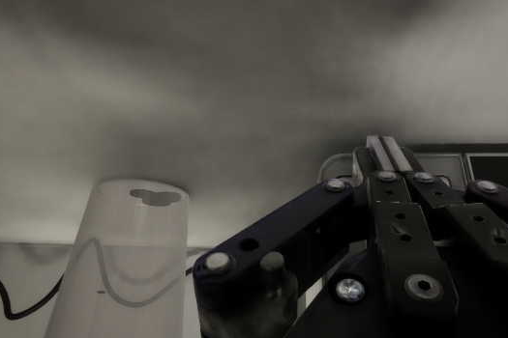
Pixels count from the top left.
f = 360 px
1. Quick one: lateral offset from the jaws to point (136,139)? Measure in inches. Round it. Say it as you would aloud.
Left: five inches.
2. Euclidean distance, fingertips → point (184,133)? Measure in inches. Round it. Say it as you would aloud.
Four inches.
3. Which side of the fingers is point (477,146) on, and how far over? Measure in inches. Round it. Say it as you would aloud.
Right: three inches.
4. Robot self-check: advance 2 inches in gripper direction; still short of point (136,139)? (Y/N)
N.
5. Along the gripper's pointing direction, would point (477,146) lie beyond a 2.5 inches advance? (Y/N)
N.
